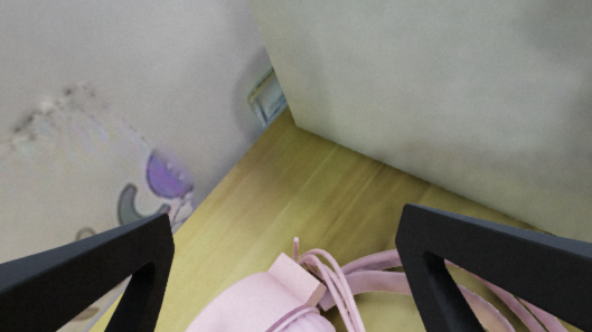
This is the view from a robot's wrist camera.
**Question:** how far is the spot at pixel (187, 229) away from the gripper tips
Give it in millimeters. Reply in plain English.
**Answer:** 221 mm from the fingertips.

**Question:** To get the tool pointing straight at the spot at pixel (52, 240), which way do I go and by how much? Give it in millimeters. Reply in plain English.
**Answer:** Translate 161 mm to the left and 77 mm down.

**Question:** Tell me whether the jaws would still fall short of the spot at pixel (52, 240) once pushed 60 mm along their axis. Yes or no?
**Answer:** Yes

